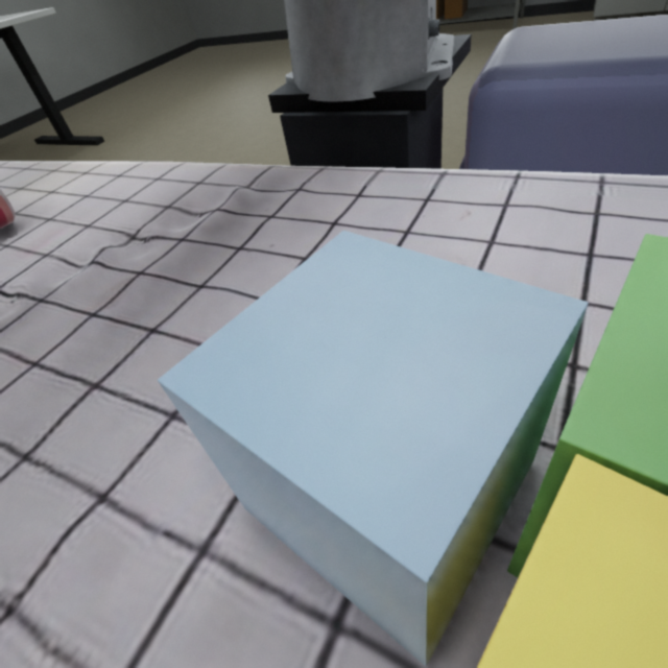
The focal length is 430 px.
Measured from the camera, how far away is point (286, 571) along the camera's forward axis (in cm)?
13.3

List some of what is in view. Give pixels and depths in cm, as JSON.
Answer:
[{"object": "blue cube", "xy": [343, 397], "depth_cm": 8.7}]

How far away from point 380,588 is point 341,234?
9.4 centimetres

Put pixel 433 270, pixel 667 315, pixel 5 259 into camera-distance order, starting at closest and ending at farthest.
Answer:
pixel 667 315 < pixel 433 270 < pixel 5 259

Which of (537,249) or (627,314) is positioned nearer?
(627,314)

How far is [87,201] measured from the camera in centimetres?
36.5

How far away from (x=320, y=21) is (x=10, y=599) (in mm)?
458

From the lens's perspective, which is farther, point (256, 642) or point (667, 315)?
point (256, 642)

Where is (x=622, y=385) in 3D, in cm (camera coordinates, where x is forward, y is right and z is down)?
(8.0, 5.4, 1.0)

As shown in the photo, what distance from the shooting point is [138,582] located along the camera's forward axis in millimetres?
135

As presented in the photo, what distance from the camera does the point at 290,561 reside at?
5.30 inches

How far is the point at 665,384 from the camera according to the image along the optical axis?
7.8 centimetres

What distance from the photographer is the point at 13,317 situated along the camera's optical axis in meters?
0.257

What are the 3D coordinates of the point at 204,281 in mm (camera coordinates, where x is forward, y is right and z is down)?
(253, -77, -31)

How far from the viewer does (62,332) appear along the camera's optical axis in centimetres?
23.8

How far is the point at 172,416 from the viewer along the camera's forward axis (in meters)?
0.182

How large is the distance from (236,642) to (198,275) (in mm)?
192

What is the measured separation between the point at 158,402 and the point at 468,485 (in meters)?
0.154
